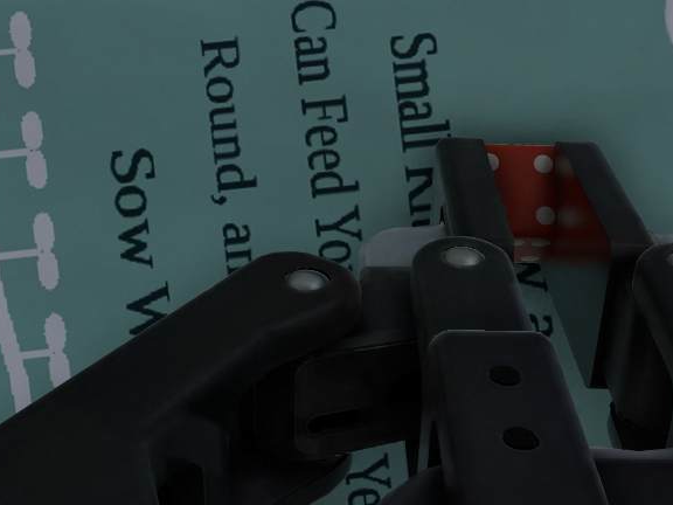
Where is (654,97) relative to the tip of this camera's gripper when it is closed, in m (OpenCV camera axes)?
(0.027, -0.018, 0.014)

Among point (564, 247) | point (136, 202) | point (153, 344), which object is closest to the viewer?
point (153, 344)

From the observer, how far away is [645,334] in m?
0.127

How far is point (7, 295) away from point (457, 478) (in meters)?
0.115

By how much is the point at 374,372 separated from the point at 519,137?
0.075 metres

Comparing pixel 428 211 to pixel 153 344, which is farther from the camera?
pixel 428 211

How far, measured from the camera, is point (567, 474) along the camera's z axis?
0.277 ft

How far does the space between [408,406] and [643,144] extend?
0.268 ft

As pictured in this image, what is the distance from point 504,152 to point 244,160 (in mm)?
44

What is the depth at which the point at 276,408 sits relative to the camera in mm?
121

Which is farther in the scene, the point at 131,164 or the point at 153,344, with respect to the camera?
the point at 131,164

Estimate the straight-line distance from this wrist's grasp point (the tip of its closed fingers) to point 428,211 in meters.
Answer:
0.017

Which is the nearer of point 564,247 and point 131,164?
point 564,247

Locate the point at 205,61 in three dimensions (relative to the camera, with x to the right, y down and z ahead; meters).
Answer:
(-0.022, -0.032, 0.181)

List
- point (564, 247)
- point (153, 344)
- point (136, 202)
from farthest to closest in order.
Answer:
point (136, 202) → point (564, 247) → point (153, 344)

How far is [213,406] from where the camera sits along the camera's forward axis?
4.07 inches

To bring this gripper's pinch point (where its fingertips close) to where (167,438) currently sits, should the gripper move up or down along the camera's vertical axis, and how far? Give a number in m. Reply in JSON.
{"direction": "down", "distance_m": 0.026}

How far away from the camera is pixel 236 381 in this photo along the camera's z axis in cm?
10.6

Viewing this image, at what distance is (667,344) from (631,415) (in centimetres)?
2.2

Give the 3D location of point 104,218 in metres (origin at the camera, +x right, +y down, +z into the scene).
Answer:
(-0.039, -0.006, 0.181)

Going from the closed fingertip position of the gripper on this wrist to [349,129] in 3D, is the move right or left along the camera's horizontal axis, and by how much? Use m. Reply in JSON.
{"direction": "left", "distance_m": 0.025}

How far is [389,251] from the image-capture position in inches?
5.38

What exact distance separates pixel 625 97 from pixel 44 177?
99 millimetres

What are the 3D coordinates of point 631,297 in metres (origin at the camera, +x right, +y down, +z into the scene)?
(0.036, 0.005, 0.129)

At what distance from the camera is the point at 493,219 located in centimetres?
13.9

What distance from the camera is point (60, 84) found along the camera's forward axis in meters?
0.181

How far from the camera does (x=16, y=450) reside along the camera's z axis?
0.301 ft
